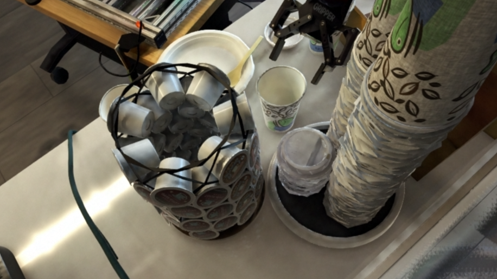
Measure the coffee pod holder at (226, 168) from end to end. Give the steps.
True span ≈ 27.8 cm
Endpoints: (174, 63), (197, 239)
Apparent span = √((197 − 174)² + (239 − 63)²) = 177 px
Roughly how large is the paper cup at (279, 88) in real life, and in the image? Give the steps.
True span ≈ 12.0 cm
Endpoints: (266, 125), (288, 66)
Apparent span = √((288 − 266)² + (125 − 66)²) = 63 px
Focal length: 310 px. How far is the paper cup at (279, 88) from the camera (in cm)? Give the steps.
Distance from the camera = focal length × true span ÷ apparent span = 310 × 12.0 ÷ 63 = 59.0 cm
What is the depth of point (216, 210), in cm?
43.0
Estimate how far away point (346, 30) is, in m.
0.49
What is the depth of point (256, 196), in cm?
51.0
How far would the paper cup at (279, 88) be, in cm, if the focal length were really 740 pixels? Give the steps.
Distance from the camera = focal length × true span ÷ apparent span = 740 × 12.0 ÷ 63 = 141.0 cm
